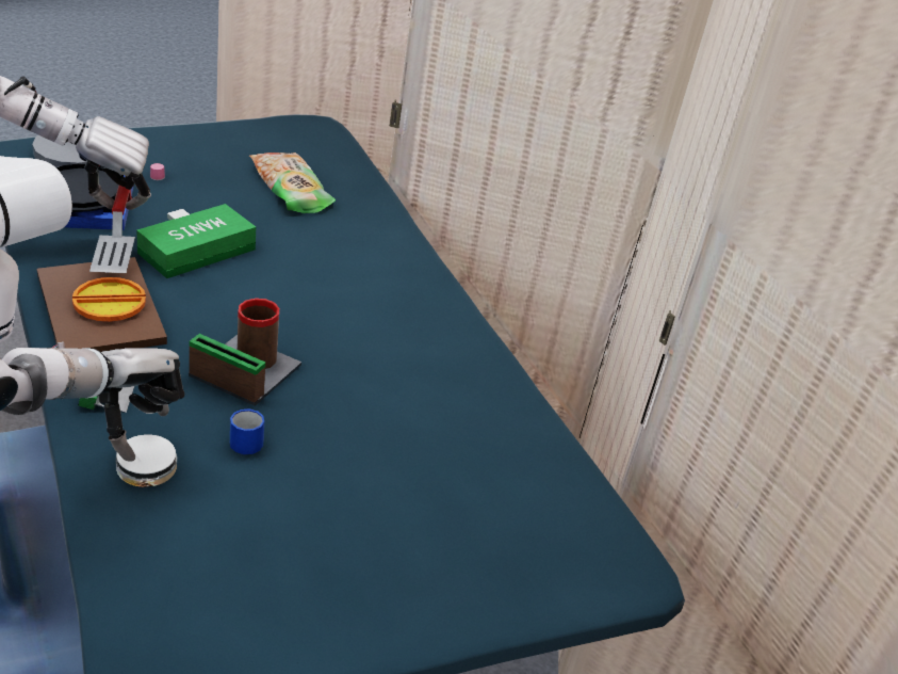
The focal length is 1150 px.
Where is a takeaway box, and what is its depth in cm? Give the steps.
Position in the image: (172, 239)
Edges: (139, 255), (246, 219)
Apparent span = sqrt((246 - 139)**2 + (255 - 219)**2) = 113 px
Real span ~ 18.8 cm
Distance from the camera = focal length * real span / apparent span = 1150 * 18.8 / 113 = 191.3 cm
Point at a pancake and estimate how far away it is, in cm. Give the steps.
Position in the image: (115, 297)
Edges: (72, 299), (145, 299)
Apparent span = 145 - 72 = 73 px
Real span ~ 10.8 cm
Distance from the camera = focal length * real span / apparent span = 1150 * 10.8 / 73 = 170.1 cm
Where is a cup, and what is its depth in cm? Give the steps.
Position in the image: (241, 434)
Edges: (247, 409), (247, 454)
Apparent span = 454 - 409 = 45 px
Real span ~ 6.0 cm
Distance from the camera = focal length * real span / apparent span = 1150 * 6.0 / 45 = 153.3 cm
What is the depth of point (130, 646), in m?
1.26
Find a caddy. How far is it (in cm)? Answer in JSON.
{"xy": [241, 367], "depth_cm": 159.4}
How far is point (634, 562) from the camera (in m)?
1.43
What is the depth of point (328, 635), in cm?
129.8
